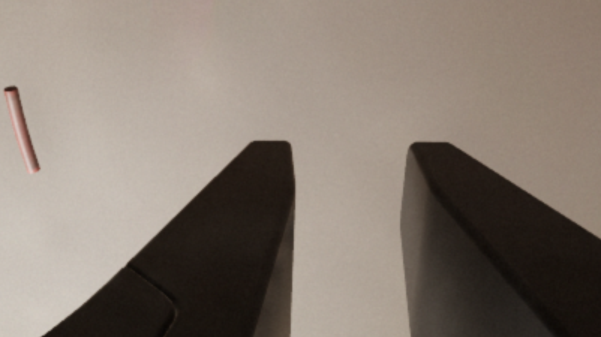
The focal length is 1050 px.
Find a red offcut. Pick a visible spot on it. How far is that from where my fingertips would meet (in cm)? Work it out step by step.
Where the fingertips would meet: pixel (345, 189), depth ≈ 11.0 cm
Red offcut: pixel (24, 141), depth ≈ 16.6 cm
Ahead = object depth - fingertip depth = 16.6 - 11.0 = 5.6 cm
Right of the fingertips ≈ -4.6 cm
Down from the fingertips ≈ -1.3 cm
Distance = √(ahead² + right² + down²) = √(5.6² + (-4.6)² + (-1.3)²) = 7.4 cm
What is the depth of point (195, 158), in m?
0.171
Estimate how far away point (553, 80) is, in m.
0.160
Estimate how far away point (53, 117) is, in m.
0.168
